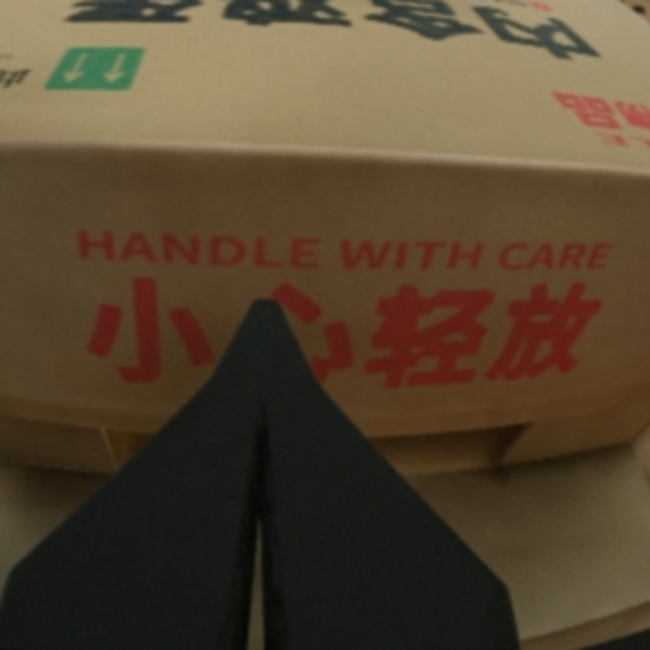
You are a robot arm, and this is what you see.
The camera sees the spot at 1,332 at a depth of 9.3 in.
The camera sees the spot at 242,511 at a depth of 2.1 in.
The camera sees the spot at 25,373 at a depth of 10.0 in.
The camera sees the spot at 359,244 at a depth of 9.0 in.
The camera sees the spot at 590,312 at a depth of 10.8 in.
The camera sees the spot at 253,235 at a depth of 8.7 in.
